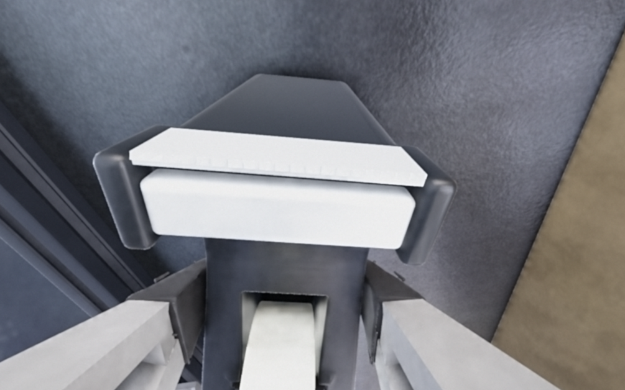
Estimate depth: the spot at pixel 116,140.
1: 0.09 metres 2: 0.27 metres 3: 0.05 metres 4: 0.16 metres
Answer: 1
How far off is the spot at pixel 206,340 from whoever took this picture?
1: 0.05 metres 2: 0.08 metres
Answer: 2
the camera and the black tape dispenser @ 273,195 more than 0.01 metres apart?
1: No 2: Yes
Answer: 2
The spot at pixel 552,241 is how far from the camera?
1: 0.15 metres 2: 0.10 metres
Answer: 2
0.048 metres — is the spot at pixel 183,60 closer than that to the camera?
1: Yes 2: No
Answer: 2
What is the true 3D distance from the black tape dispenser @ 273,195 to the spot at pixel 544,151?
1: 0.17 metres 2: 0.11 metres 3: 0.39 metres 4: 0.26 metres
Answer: 2
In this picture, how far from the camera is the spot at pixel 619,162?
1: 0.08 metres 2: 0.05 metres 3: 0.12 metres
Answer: 1
